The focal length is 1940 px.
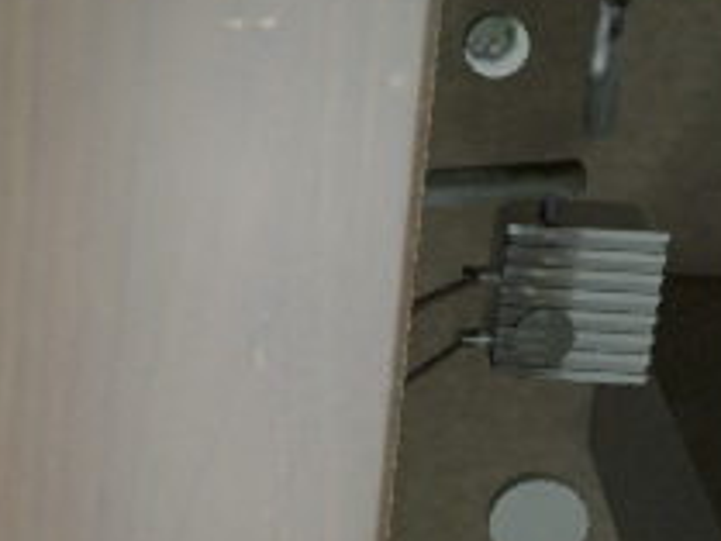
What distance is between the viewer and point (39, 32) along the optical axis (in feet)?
1.458

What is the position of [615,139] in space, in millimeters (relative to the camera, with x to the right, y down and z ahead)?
(177, -91, 1378)

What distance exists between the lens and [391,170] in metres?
0.461

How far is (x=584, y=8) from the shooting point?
4.402ft

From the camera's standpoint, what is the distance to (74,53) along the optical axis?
44.7cm

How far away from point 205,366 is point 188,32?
8.5cm

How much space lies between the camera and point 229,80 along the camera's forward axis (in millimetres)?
451

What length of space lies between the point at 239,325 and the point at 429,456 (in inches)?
39.43

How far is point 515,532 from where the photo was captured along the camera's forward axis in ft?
3.683

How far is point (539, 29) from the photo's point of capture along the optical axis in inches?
52.98

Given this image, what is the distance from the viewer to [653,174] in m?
1.388

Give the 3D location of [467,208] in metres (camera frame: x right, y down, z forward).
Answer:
(0.075, -0.044, 1.392)

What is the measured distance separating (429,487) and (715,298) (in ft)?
0.854

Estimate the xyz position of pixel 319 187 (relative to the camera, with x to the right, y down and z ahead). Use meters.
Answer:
(-0.010, -0.020, 0.462)

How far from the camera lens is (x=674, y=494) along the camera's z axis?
1.177m
